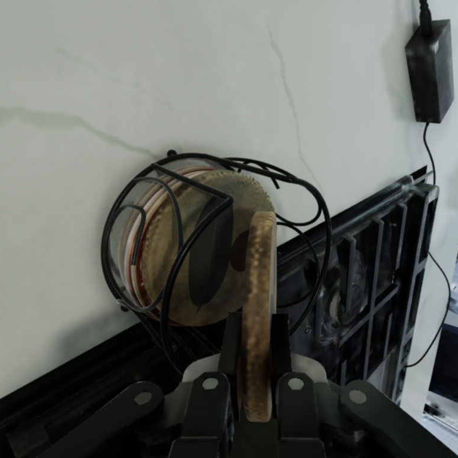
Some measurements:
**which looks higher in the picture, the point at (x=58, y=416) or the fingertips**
the fingertips

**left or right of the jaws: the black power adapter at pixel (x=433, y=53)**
right

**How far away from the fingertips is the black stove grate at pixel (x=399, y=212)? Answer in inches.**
13.6

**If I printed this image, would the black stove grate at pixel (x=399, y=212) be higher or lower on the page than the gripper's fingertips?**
higher

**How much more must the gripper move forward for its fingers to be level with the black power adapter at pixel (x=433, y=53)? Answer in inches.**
11.8

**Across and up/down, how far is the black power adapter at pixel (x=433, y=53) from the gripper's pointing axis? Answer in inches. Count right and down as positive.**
[7.1, -5.3]

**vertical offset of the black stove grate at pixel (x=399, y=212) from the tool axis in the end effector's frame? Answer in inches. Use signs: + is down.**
1.8

